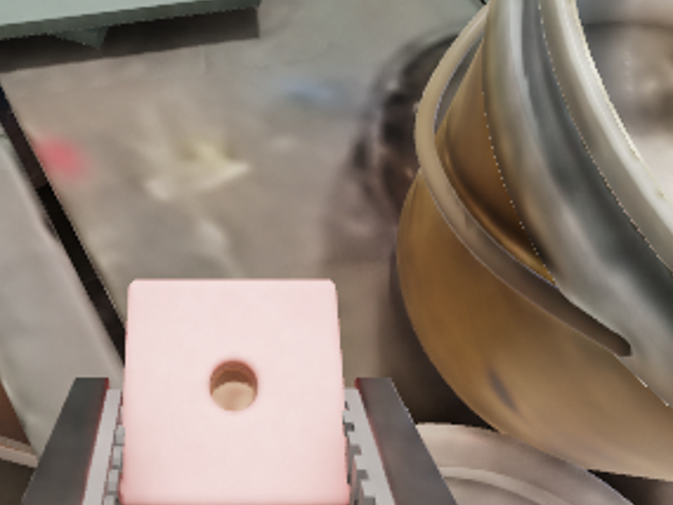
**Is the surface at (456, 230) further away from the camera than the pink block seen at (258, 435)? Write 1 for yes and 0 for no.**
1

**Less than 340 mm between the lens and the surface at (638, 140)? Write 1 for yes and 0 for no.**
1

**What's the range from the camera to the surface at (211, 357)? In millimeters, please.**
95 mm

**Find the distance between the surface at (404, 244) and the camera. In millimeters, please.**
192 mm

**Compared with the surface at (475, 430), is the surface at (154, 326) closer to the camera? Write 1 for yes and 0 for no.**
1

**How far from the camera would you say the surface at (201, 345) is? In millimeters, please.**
95 mm

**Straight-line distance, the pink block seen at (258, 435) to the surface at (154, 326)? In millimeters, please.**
20 mm

